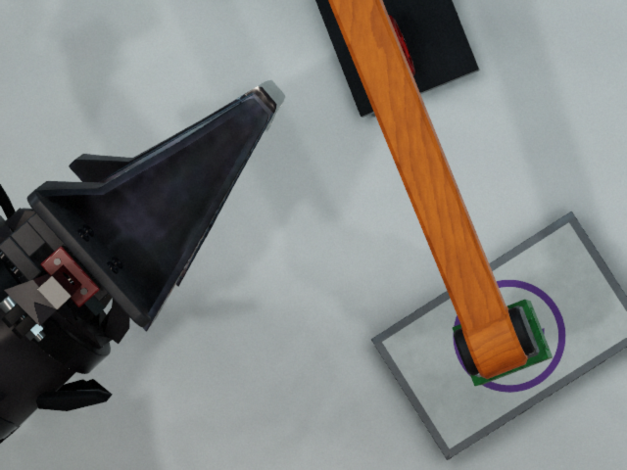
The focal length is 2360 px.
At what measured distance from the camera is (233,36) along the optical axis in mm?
1019

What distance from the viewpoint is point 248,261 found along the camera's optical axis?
1.014 meters

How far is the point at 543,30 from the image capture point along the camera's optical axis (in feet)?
3.278

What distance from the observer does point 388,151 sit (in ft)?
3.303

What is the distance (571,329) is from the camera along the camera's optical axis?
983 mm

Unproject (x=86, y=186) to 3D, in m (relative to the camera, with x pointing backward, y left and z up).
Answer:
(-0.820, 0.079, 0.017)

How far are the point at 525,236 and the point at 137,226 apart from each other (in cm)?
22.4

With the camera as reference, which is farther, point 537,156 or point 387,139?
point 537,156

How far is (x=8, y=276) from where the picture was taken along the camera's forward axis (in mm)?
840

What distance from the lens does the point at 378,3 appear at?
847 millimetres

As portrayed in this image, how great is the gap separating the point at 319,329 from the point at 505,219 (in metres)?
0.092

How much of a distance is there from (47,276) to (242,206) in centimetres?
22.1

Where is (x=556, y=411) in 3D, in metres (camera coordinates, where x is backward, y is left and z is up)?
(-0.991, -0.102, -0.074)

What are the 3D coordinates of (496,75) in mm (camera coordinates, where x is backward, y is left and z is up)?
(-1001, -77, 67)

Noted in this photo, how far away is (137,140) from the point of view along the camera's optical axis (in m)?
1.024

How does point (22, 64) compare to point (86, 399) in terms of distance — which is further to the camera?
point (22, 64)

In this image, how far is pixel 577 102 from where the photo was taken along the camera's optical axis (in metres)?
0.995

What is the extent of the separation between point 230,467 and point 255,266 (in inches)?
3.41

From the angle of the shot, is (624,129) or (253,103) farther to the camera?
(624,129)

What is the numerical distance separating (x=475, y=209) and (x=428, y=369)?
0.233 feet

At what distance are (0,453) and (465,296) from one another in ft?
0.865
